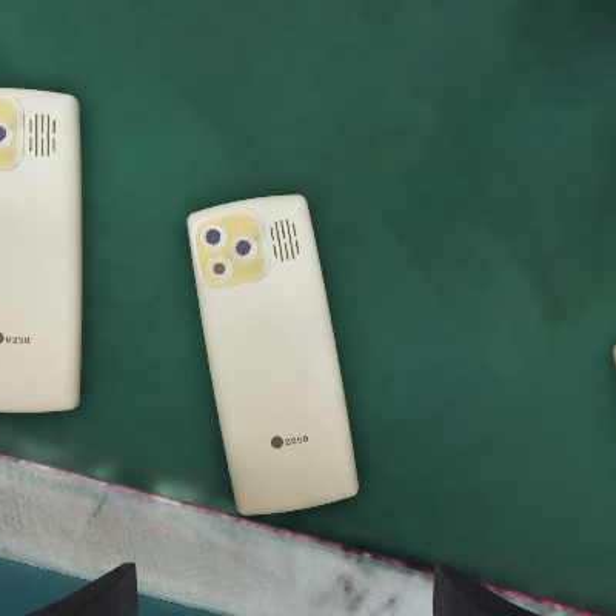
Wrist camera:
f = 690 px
- point x=478, y=43 left/right of gripper: right
- point x=205, y=371 left/right of gripper: left
- point x=465, y=134 left/right of gripper: right
- side offset from the jaws to the beige phone case near x=276, y=422: 0.6 cm to the left
